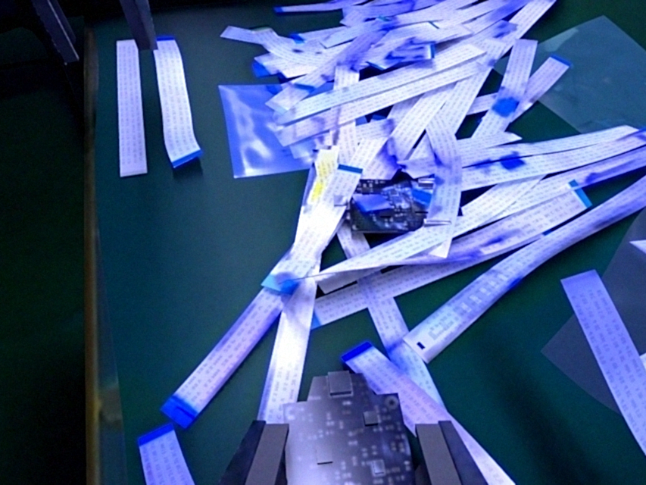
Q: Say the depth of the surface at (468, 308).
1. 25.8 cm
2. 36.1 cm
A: 1. 25.8 cm
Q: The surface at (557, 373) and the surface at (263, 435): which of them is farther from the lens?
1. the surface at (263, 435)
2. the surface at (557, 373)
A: 2. the surface at (557, 373)
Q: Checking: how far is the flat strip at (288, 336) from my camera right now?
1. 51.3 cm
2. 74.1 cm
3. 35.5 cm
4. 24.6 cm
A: 4. 24.6 cm
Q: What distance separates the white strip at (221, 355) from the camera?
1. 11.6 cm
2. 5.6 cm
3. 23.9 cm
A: 3. 23.9 cm
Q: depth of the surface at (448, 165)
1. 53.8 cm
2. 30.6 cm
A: 2. 30.6 cm
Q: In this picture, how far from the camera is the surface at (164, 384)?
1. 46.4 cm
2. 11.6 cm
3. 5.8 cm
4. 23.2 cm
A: 4. 23.2 cm
